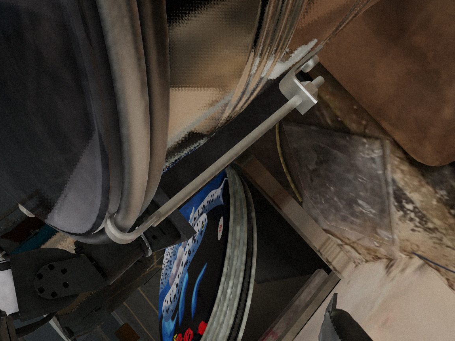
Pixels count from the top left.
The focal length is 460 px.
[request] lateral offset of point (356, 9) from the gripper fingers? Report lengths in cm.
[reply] 9.0 cm to the right
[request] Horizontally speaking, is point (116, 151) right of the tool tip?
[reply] No
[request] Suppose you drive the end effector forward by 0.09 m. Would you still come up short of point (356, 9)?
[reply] Yes
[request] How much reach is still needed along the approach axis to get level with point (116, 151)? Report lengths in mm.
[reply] 43 mm
